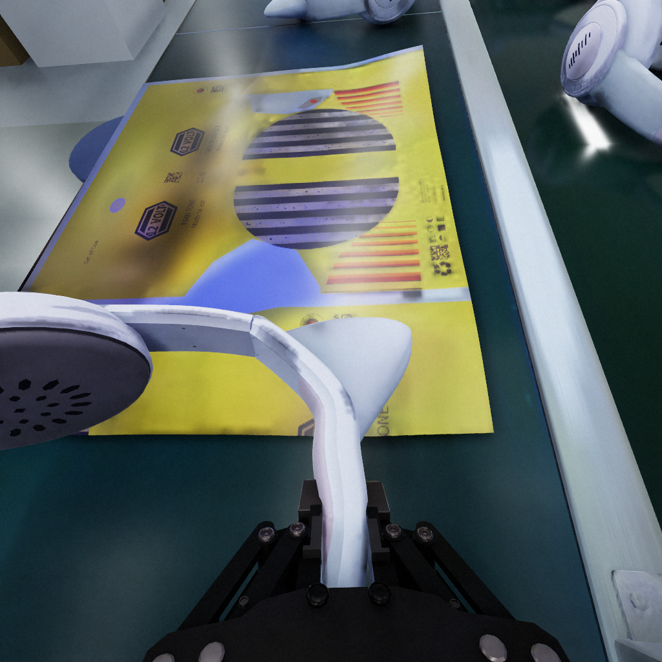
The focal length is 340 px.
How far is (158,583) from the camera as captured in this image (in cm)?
17.6

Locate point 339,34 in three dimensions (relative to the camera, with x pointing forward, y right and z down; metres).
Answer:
(0.472, 0.011, -0.416)

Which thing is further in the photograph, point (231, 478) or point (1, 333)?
point (231, 478)

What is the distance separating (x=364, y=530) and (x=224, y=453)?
119mm

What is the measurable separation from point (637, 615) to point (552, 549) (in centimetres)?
3.7

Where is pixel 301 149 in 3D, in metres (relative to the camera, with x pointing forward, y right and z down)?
(0.345, -0.030, -0.187)

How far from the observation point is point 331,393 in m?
0.134

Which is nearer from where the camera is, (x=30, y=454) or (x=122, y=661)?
(x=122, y=661)

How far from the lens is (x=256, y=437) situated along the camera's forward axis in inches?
8.21

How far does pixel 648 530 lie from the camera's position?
16.9cm

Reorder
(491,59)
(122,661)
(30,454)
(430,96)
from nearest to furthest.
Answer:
(122,661) → (30,454) → (430,96) → (491,59)

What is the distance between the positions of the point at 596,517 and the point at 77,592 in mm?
273

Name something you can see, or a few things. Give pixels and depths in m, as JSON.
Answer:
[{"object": "white headphones", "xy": [81, 352], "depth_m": 0.126}]

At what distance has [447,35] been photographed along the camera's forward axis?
0.445 metres

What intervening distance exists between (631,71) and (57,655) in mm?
559

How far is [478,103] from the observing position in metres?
0.360

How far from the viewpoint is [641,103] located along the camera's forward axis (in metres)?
0.290

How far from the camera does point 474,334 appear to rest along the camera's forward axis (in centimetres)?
22.4
